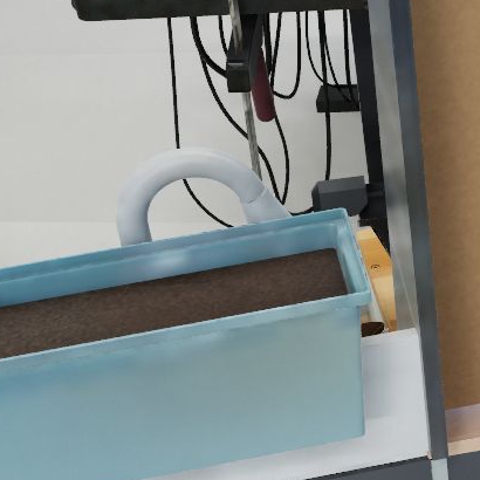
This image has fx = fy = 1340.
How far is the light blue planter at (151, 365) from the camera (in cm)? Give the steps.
Physical span ≈ 14.6 cm
Endpoints: (130, 244), (171, 474)
Apparent span = sqrt((171 - 130)^2 + (474 - 244)^2) = 234 px
Distance = focal length * physical span / apparent span = 1340 * 14.6 / 234 = 83.6 cm
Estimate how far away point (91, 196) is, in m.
2.36
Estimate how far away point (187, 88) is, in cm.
267.0
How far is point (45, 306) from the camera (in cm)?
83.9
